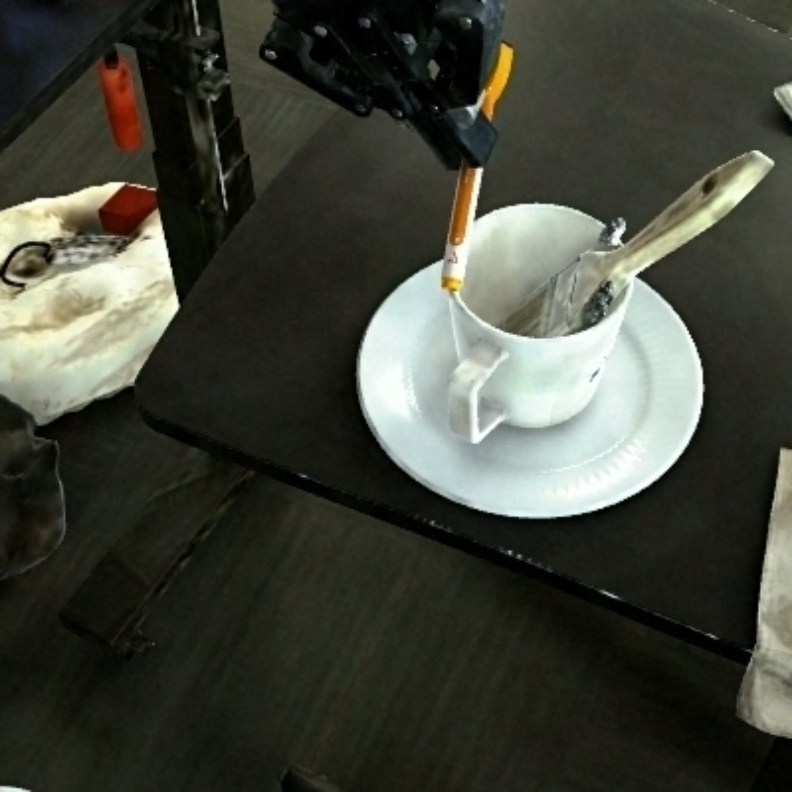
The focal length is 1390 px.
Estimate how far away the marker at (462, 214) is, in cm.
66.1
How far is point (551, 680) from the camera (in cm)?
142.5
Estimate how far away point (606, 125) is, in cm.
90.1
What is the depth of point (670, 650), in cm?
143.7
